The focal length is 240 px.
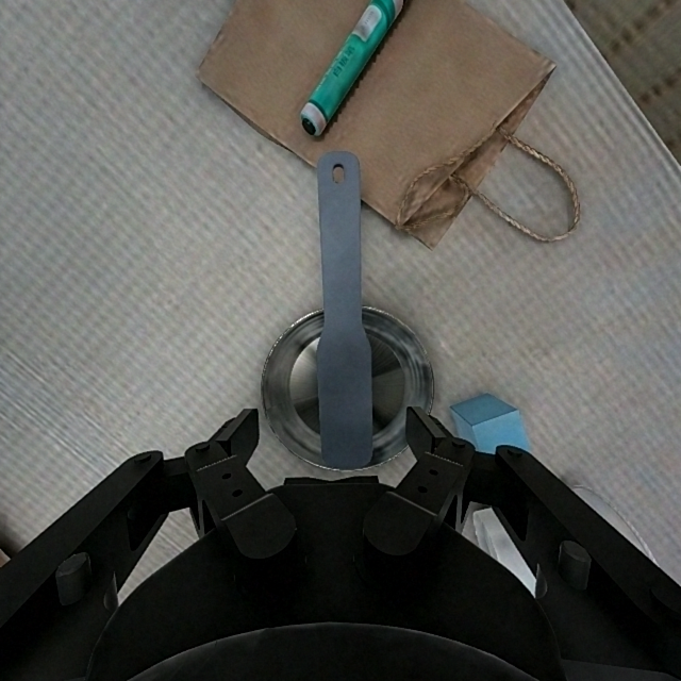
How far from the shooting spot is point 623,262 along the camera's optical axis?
19.6 cm

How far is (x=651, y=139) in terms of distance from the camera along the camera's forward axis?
0.185 meters

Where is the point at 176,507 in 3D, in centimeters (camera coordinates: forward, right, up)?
(8.9, -6.0, -6.1)

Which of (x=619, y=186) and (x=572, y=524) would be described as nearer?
(x=572, y=524)

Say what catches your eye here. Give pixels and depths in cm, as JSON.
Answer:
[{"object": "gray spatula", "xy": [344, 352], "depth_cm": 16.6}]

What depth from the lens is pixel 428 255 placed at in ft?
0.632

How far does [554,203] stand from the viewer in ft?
0.621

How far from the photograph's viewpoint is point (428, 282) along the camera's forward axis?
0.195 metres

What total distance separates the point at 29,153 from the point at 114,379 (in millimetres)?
174

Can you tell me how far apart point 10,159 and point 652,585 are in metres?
0.374

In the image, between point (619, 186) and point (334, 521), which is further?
point (619, 186)

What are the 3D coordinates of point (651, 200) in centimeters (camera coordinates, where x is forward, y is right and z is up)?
(19.0, 24.3, 10.9)

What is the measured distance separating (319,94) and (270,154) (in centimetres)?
5.0

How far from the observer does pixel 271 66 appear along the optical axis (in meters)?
0.168

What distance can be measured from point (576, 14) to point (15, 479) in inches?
27.64

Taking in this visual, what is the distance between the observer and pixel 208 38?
0.171 metres

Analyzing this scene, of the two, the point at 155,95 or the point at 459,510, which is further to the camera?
the point at 155,95

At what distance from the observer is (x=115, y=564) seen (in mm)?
67
